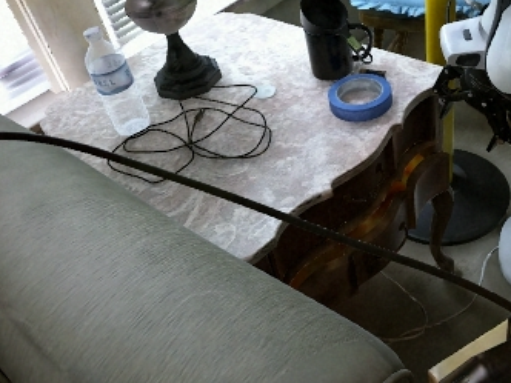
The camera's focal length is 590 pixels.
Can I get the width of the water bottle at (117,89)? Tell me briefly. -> Approximately 2.5 in.
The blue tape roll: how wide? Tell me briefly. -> Best guess: 4.3 in.
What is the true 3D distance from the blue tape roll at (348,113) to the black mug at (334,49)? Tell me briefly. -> Roughly 5.5 in in a straight line.
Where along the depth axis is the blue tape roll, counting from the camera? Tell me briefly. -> 38.4 in or so.
